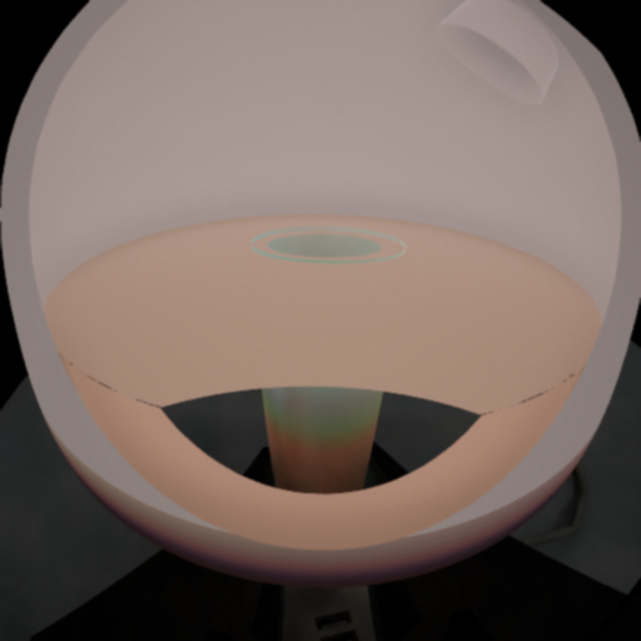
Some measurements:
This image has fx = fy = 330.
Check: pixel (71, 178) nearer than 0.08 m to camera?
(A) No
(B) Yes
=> (B) Yes
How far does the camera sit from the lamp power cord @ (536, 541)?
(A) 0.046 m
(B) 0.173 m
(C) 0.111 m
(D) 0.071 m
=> (C) 0.111 m
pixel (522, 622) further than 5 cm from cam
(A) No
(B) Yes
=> (A) No
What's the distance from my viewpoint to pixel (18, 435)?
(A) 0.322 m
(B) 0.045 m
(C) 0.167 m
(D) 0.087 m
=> (C) 0.167 m
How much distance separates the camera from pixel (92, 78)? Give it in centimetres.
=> 2.9 cm.
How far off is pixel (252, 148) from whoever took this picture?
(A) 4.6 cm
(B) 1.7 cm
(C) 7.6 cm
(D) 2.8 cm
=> (C) 7.6 cm
